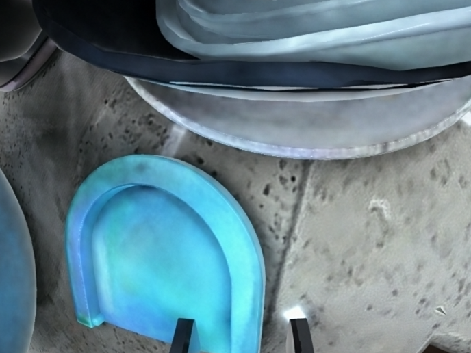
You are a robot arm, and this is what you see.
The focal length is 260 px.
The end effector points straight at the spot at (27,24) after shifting 93 millimetres to the left and 140 millimetres up.
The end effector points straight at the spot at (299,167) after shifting 24 millimetres to the right and 68 millimetres up.
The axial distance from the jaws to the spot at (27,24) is 8 millimetres.
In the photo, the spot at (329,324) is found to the right of the gripper.
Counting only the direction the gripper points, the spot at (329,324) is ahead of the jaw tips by 7 millimetres.
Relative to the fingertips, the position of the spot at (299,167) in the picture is higher.
